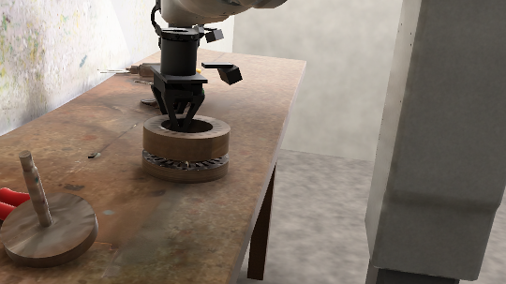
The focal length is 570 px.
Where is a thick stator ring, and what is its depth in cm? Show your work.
Position in the image: (209, 140)
Opposite edges: (142, 136), (229, 139)
Size in the image = √((229 - 142)² + (139 - 136)²) = 87 px
True size ≈ 13.3 cm
Depth = focal length · true size / size in the image = 570 · 13.3 / 87 = 87.1 cm
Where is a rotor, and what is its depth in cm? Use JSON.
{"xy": [25, 241], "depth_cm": 61.1}
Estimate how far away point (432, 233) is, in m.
0.811
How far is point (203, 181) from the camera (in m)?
0.866
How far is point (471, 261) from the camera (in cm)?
81.8
